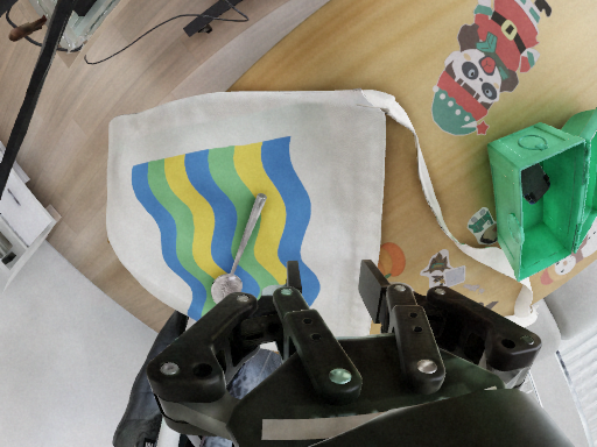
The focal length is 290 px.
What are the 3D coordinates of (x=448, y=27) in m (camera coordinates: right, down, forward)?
(0.110, -0.145, 0.162)

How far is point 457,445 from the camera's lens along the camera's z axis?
1.06 inches

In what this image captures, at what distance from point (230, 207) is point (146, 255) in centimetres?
12.6

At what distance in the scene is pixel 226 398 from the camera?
0.237ft

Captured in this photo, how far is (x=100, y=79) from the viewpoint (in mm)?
1008

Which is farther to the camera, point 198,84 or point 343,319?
point 198,84

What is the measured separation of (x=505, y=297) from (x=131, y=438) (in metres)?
0.714

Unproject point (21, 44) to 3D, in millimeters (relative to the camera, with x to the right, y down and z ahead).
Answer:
(-1449, -937, 824)

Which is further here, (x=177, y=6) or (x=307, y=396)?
(x=177, y=6)

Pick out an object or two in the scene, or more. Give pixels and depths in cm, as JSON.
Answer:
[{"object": "silver spoon", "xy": [230, 285], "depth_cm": 32.2}]

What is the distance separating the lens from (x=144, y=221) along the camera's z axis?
10.52 inches

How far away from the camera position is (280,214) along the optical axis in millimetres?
260

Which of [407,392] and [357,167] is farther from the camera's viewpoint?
[357,167]

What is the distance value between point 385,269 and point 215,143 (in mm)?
215

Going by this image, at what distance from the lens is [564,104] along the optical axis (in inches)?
7.07

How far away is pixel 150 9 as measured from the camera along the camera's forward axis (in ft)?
2.784

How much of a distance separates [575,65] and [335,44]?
23.3 centimetres

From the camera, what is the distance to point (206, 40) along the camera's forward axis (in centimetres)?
94.5
